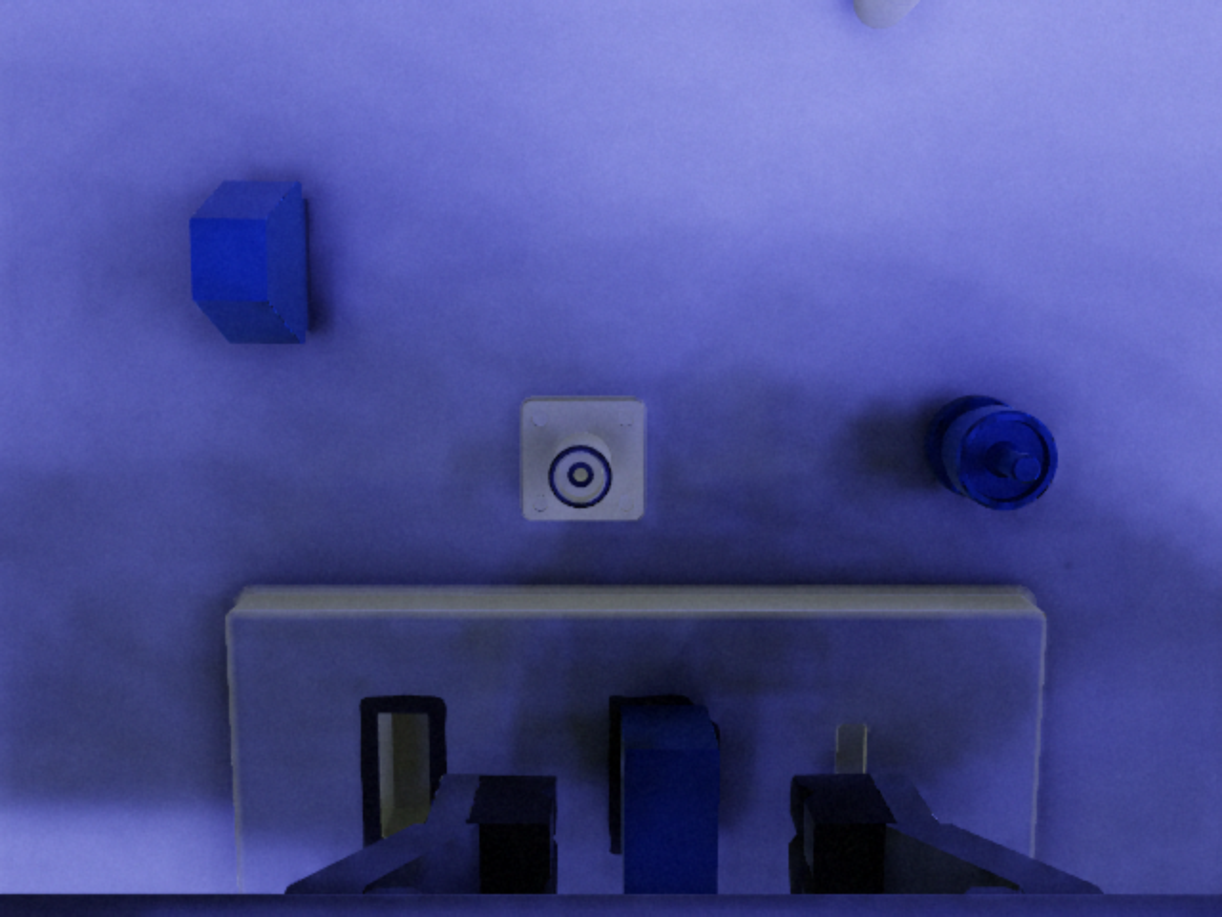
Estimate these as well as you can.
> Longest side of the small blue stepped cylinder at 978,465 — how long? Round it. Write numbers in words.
Two centimetres
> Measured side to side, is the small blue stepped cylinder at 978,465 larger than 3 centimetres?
No
